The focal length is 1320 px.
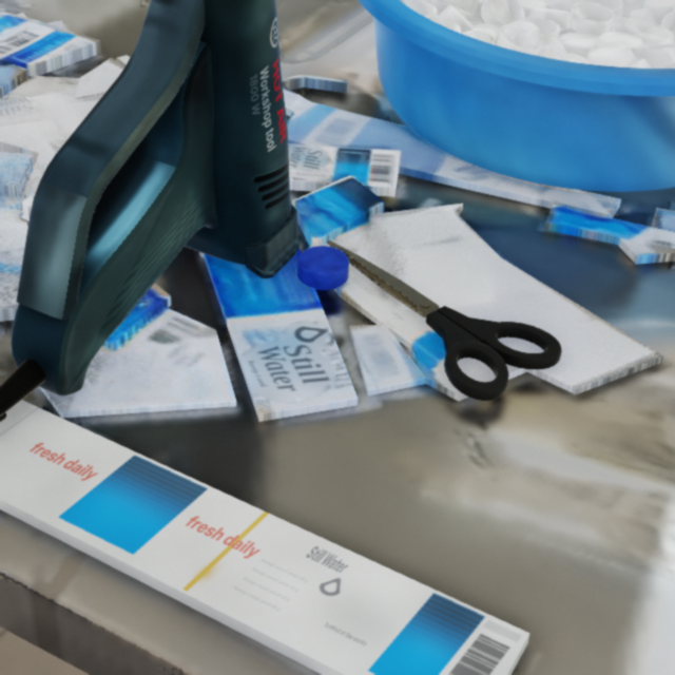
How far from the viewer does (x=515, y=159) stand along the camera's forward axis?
83.0 centimetres

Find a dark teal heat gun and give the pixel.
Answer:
(84,256)

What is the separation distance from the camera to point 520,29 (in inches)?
34.22

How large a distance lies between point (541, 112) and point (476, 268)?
110mm

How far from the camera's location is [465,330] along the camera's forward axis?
708 millimetres

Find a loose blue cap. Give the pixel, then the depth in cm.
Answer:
(319, 265), 74.2 cm

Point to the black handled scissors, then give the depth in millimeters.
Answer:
(485, 335), 702 millimeters

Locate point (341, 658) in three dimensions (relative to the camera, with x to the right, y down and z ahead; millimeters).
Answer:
(2, 130, 536)

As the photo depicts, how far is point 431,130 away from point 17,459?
0.373m

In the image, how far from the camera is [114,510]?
1.954 ft

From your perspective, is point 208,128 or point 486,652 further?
point 208,128

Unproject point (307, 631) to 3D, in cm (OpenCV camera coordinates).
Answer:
(-1.2, 12.1, 54.7)

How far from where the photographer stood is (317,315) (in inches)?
28.40

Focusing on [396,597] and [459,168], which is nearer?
[396,597]

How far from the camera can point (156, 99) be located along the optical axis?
2.072 ft

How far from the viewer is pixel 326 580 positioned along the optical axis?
0.569m

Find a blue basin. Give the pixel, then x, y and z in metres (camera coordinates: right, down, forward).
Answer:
(582, 116), at (0.147, -0.133, 0.793)

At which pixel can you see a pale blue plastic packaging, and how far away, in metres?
(336, 123), 0.888 metres

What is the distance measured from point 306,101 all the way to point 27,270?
1.121 feet

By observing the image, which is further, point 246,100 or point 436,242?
point 436,242

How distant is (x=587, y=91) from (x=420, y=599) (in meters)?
0.340

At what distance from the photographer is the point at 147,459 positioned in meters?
0.623
